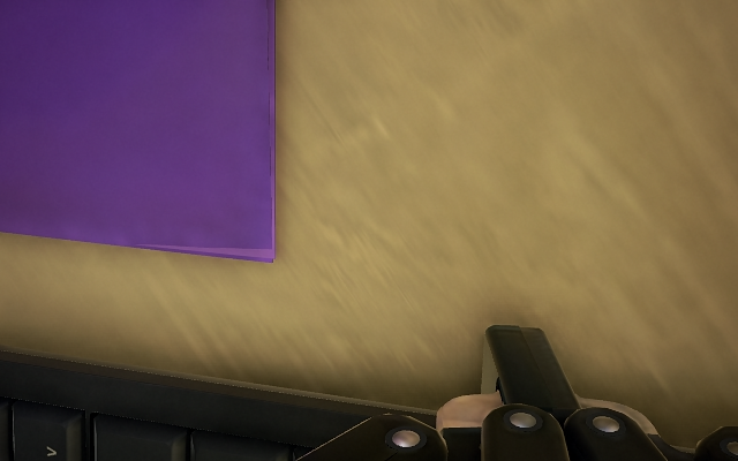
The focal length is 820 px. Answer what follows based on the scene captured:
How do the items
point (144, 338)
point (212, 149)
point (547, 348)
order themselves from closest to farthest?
1. point (547, 348)
2. point (212, 149)
3. point (144, 338)

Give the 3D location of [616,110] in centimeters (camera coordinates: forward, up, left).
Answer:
(15.7, 2.3, -4.7)

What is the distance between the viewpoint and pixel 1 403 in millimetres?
190

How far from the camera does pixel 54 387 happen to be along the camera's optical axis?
188 millimetres

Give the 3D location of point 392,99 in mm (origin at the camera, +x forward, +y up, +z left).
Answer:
(167, 27, -5)

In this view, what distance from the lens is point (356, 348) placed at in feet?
0.604

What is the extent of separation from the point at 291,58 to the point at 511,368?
7.7 cm

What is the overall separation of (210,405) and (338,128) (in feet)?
0.218

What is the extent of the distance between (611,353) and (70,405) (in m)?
0.121

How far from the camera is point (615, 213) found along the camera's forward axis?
0.162m

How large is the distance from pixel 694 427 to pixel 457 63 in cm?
9.0

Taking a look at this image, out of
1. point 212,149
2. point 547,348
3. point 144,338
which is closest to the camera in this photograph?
point 547,348

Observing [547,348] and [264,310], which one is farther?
[264,310]

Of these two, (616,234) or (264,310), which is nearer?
(616,234)

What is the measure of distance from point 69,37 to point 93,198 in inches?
1.42

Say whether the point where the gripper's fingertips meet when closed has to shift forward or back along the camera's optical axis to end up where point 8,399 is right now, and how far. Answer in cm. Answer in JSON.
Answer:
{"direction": "forward", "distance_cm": 2.1}

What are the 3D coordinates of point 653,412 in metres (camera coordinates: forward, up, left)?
(0.172, -0.038, -0.060)

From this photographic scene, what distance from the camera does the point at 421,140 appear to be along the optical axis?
0.550 ft

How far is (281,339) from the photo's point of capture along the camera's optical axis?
0.617 ft

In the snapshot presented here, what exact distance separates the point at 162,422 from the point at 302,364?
0.110 ft

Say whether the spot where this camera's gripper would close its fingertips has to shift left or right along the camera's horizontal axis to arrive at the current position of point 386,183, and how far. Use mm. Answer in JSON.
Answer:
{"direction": "left", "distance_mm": 26}

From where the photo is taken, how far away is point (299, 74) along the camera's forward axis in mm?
170

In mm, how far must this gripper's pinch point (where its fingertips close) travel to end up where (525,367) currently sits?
24

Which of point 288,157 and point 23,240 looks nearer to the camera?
point 288,157

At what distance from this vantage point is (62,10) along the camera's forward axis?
0.174 meters

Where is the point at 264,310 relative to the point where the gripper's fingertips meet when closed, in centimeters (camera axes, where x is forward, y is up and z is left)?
(1.6, 1.0, 5.3)

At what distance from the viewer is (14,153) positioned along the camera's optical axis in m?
0.188
